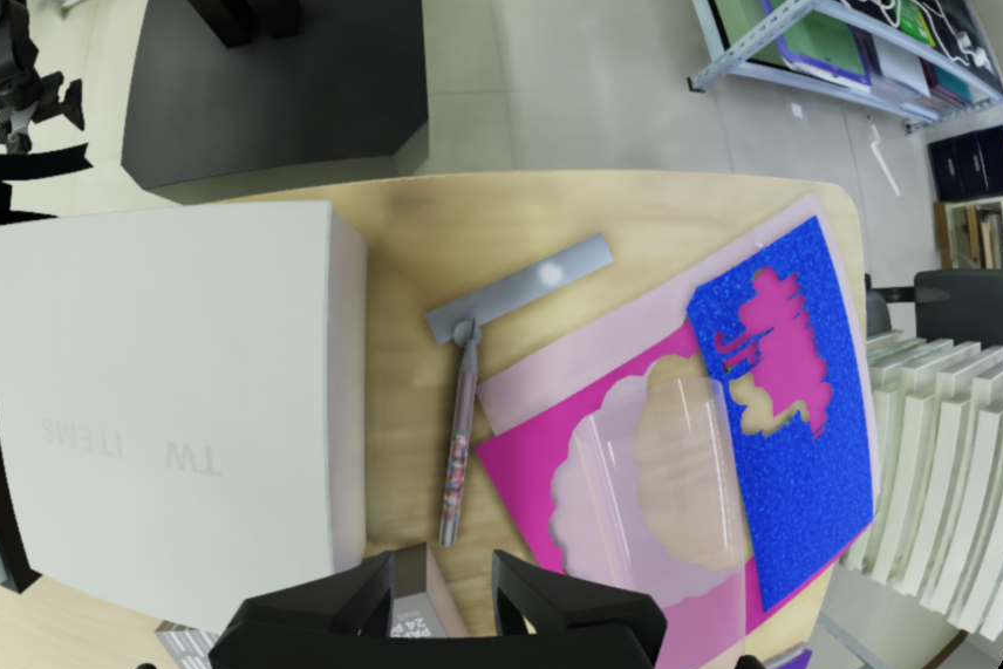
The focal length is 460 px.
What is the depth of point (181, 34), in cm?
70.1
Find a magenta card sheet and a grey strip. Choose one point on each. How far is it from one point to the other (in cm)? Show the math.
Magenta card sheet: at (531, 468), depth ≈ 26.0 cm
Grey strip: at (553, 273), depth ≈ 25.8 cm
Difference across the image ≈ 11.6 cm
Depth difference = 26.0 - 25.8 = 0.2 cm
Total distance = sqrt(difference across the image^2 + depth difference^2) = sqrt(11.6^2 + 0.2^2) = 11.6 cm
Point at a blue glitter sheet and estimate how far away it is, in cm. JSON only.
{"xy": [787, 519], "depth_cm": 26.3}
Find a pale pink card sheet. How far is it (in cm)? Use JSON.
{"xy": [513, 407], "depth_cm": 26.0}
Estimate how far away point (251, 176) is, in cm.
74.7
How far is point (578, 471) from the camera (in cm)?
26.2
